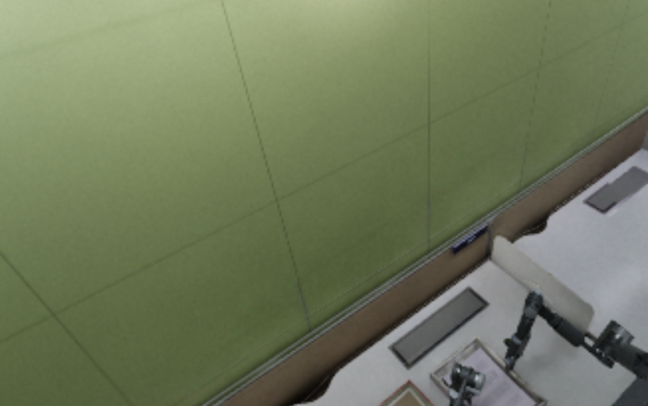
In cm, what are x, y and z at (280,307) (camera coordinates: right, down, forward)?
(-12.0, 35.7, 174.0)

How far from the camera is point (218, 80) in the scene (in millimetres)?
1156

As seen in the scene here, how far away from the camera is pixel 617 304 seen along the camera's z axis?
6.695 ft

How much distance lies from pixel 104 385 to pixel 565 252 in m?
2.018

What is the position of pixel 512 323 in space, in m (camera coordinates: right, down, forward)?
(0.866, 0.531, 2.070)

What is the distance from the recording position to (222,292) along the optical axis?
1545mm

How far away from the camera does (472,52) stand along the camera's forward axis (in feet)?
5.102

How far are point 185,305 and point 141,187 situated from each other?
44.0 centimetres

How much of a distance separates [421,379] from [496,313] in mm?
463

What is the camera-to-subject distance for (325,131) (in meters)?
1.410

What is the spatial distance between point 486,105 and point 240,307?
114.1cm

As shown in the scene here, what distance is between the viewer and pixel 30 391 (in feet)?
4.488

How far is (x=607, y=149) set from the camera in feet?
8.346

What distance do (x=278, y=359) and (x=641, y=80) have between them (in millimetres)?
2361

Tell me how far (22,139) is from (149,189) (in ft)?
0.907

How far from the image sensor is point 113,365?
147.1 centimetres

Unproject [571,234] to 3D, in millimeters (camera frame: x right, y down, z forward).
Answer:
(1327, 161, 2364)

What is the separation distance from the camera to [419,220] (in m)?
1.922
